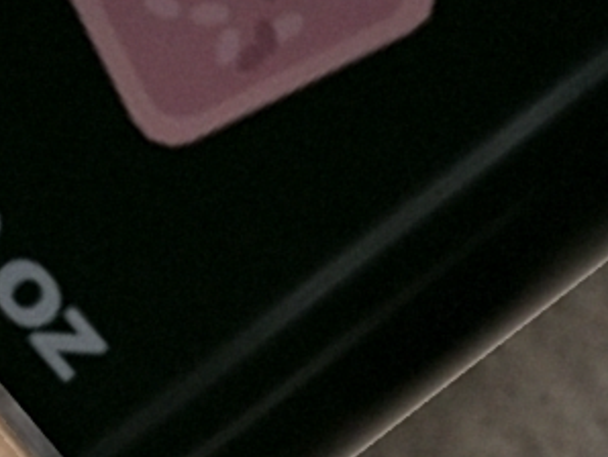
- the point at x=180, y=435 observed depth: 3.9 inches
- camera depth of the point at x=458, y=45: 3.7 inches
- the point at x=392, y=423 depth: 4.2 inches
- the point at x=576, y=88 depth value: 3.7 inches
- Distance (the point at x=470, y=182, the point at x=576, y=88): 0.3 inches
- the point at x=217, y=382 depth from viewpoint: 3.8 inches
